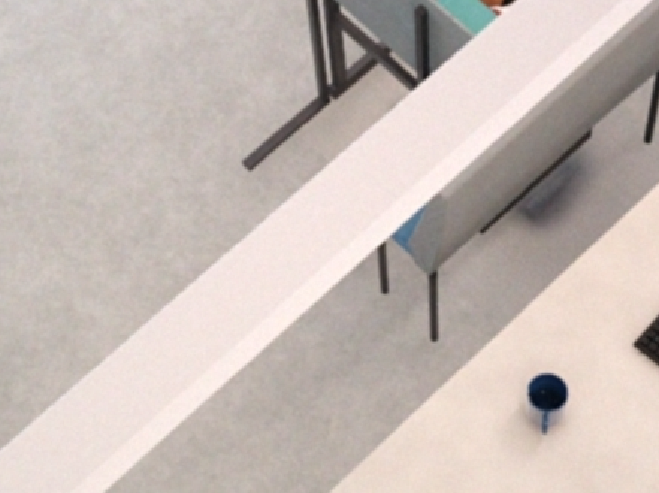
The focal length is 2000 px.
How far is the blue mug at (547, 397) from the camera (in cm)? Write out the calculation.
Actual span ~ 11.5 cm
Edge pixels: (547, 373), (547, 432)
Span in pixels = 432 - 373 = 59 px
Depth = focal length * actual span / span in pixels = 2000 * 11.5 / 59 = 389.8 cm
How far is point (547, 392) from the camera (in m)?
3.91
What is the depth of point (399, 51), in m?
4.44
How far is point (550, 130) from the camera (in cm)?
415.2
